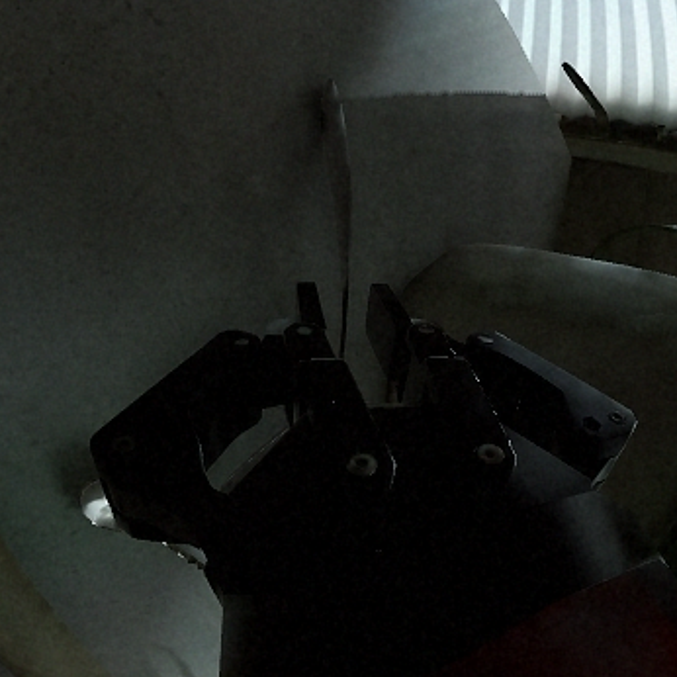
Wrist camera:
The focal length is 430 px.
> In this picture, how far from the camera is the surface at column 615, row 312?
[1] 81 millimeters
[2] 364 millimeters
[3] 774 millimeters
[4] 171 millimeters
4
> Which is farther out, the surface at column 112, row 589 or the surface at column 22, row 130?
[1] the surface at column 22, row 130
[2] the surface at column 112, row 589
2
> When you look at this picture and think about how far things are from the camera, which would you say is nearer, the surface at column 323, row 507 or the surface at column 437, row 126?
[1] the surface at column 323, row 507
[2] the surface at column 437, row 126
1
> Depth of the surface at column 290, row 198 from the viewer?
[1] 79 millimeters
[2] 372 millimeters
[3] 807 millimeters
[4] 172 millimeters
4
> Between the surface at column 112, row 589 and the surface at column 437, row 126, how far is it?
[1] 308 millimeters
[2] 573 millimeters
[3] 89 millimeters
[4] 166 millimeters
1
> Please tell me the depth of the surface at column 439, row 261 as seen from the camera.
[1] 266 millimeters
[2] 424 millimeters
1
